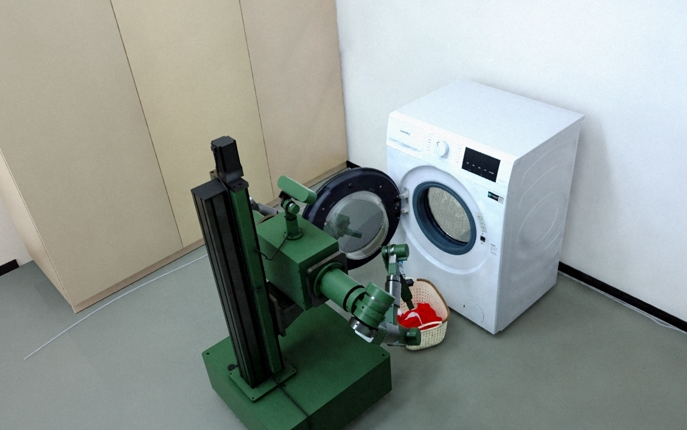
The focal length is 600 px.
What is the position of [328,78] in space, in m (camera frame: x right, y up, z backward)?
(-0.082, 0.772, -3.374)

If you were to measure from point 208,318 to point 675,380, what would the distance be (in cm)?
195.3

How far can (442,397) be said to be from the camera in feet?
7.535

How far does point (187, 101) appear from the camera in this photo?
9.258ft

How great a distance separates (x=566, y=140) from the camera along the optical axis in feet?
7.369

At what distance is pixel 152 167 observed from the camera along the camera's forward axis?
2825 mm

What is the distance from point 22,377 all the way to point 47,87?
1.229 meters

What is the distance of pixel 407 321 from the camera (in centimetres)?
251.6

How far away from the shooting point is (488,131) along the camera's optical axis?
2229mm

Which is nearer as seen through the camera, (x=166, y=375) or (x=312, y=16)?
(x=166, y=375)

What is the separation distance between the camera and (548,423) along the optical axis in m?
2.169

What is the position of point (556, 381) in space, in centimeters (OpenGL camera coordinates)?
(82.5, -64.1, -231.7)

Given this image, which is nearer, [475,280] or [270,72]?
[475,280]

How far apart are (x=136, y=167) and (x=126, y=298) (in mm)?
654

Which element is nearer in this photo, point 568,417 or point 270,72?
point 568,417

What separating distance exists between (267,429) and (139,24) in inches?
67.85

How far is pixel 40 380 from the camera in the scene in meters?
2.534
